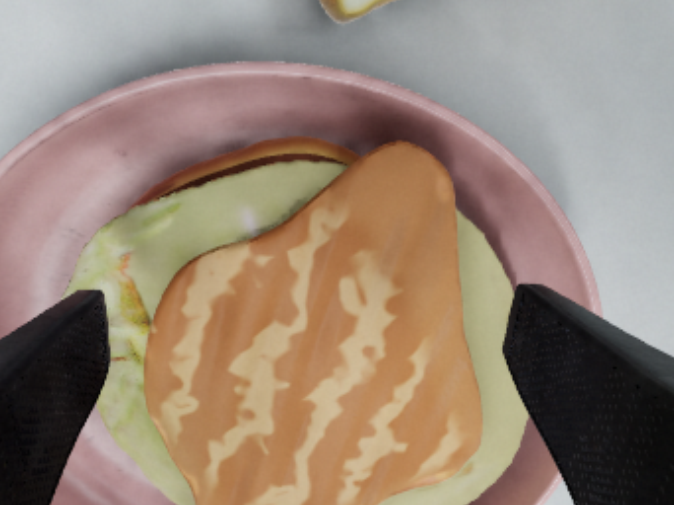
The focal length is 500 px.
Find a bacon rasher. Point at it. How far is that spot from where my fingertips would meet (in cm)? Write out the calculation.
Where the fingertips would meet: pixel (309, 322), depth: about 12.6 cm
Bacon rasher: pixel (304, 332), depth: about 15.5 cm
Ahead = object depth - fingertip depth = 15.5 - 12.6 = 2.9 cm
Right of the fingertips: about -0.2 cm
Down from the fingertips: about 1.0 cm
Distance = sqrt(ahead^2 + right^2 + down^2) = sqrt(2.9^2 + (-0.2)^2 + 1.0^2) = 3.1 cm
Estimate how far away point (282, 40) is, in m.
0.154
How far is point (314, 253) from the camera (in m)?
0.147
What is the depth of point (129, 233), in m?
0.145
